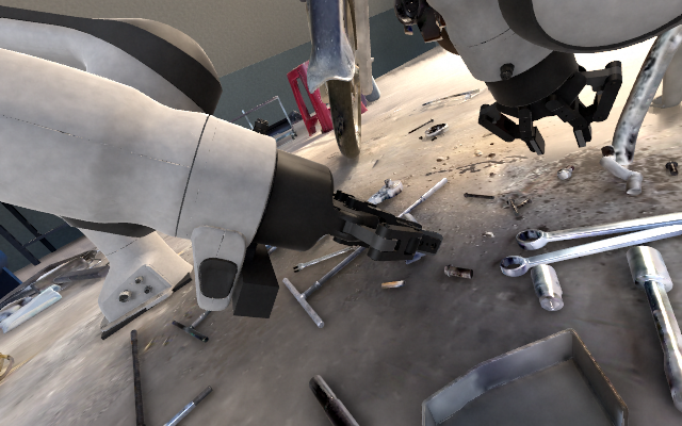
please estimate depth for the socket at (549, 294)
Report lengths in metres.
0.258 m
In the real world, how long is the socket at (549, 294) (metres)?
0.044 m
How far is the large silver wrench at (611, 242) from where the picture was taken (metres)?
0.290 m
